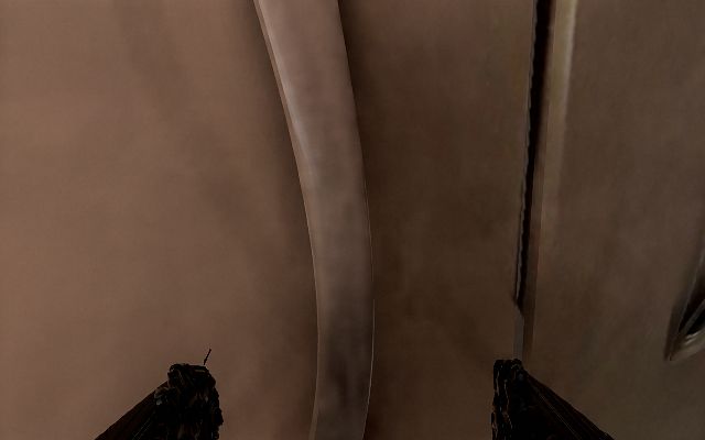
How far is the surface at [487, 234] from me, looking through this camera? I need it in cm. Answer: 17.6cm.
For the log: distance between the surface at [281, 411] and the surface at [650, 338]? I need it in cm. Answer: 14.8cm.
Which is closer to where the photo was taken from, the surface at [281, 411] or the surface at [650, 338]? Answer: The surface at [281, 411].
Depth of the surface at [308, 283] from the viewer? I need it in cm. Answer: 15.0cm.
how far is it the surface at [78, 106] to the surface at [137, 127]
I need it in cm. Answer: 1.1cm.
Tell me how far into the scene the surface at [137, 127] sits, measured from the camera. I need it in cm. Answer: 12.0cm.
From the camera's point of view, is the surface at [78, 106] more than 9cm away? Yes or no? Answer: Yes.
